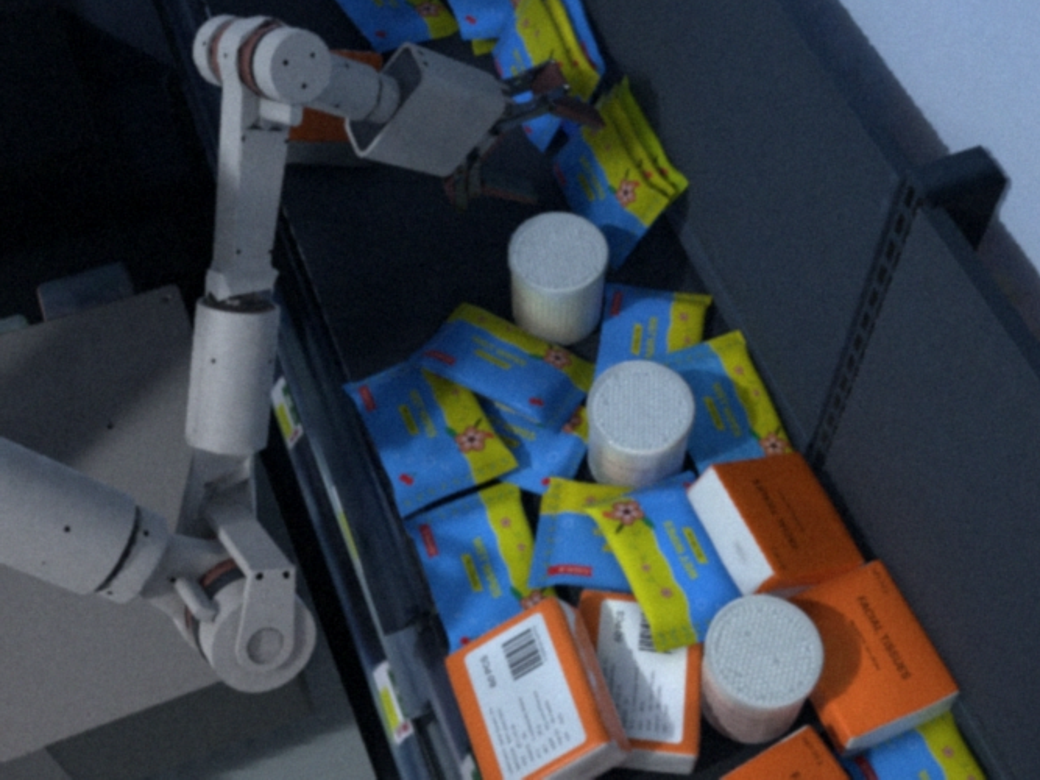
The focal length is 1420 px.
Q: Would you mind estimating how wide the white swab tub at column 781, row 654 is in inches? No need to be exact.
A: 3
